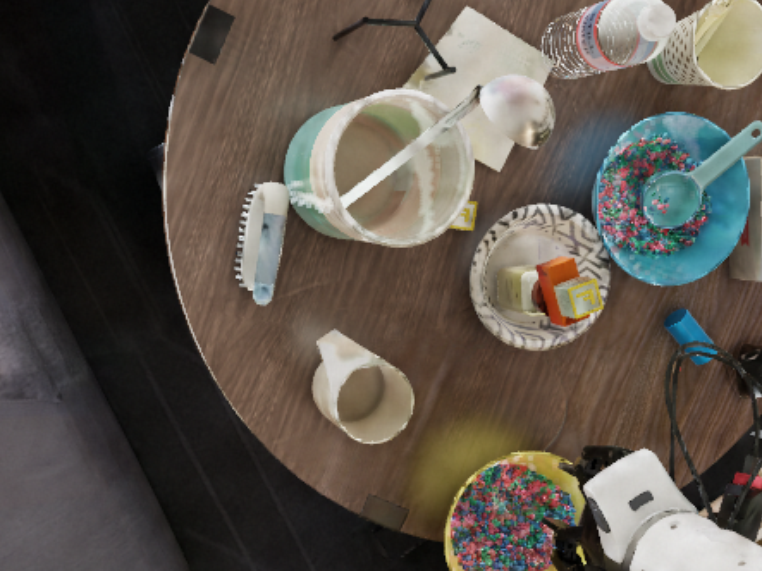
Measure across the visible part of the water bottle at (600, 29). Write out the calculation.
Actual size ≈ 6.0 cm
Opposite edges: (594, 5), (610, 70)
Size in the image = sqrt((610 - 594)^2 + (70 - 5)^2) = 67 px
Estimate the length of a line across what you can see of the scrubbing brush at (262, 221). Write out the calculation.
Actual size ≈ 10.6 cm
Opposite edges: (252, 293), (268, 182)
Size in the image = sqrt((268 - 252)^2 + (293 - 182)^2) = 112 px
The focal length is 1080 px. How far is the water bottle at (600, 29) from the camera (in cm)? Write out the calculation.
Distance = focal length * actual size / size in the image = 1080 * 6.0 / 67 = 96.7 cm
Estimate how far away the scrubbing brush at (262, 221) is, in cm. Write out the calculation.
Distance = focal length * actual size / size in the image = 1080 * 10.6 / 112 = 102.2 cm
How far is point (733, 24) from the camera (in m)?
1.082
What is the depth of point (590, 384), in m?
1.186
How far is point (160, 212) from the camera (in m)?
2.056
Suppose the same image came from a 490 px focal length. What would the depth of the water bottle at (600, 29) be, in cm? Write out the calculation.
Distance = focal length * actual size / size in the image = 490 * 6.0 / 67 = 43.9 cm
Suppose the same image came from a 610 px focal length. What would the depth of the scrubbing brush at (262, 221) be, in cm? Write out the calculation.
Distance = focal length * actual size / size in the image = 610 * 10.6 / 112 = 57.7 cm
